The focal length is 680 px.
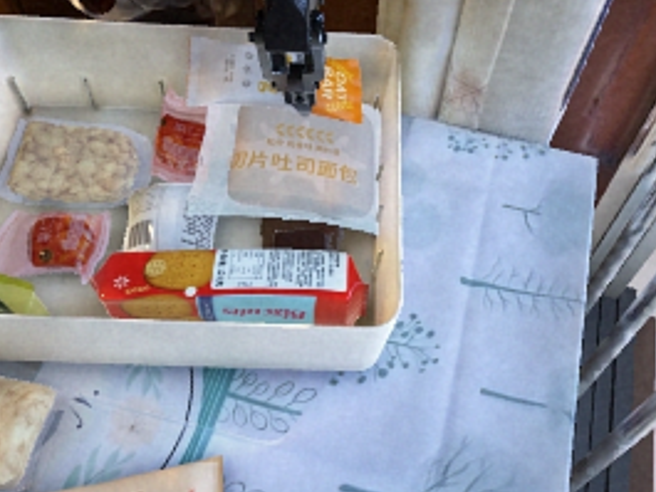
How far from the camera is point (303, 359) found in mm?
441

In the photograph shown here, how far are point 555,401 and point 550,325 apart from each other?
0.06 meters

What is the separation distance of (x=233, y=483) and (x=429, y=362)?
15.0 centimetres

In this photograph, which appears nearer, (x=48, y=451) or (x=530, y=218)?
(x=48, y=451)

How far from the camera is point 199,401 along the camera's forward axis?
0.45m

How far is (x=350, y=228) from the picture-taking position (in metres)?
0.53

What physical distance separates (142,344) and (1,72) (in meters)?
0.28

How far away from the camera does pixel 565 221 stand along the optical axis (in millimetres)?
535

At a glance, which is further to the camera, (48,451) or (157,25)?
(157,25)

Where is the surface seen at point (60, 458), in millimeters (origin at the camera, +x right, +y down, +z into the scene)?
(-164, 132, 435)

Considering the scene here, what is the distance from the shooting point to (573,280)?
19.90 inches

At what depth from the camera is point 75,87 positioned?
0.57 meters

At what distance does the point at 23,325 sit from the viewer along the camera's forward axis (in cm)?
39.8

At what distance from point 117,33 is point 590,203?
15.60 inches

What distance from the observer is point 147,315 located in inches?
17.58

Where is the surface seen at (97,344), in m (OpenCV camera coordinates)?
(-0.139, 0.061, 0.427)

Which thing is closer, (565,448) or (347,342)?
(347,342)

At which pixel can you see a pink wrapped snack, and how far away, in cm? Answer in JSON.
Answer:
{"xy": [75, 246], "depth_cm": 48.7}
